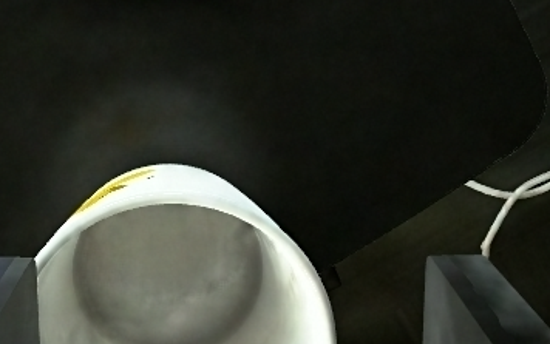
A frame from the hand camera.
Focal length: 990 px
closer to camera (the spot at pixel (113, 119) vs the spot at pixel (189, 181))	the spot at pixel (189, 181)
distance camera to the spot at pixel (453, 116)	0.370 meters
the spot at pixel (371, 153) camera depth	0.369 meters
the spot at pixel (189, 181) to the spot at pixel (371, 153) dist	0.094 meters
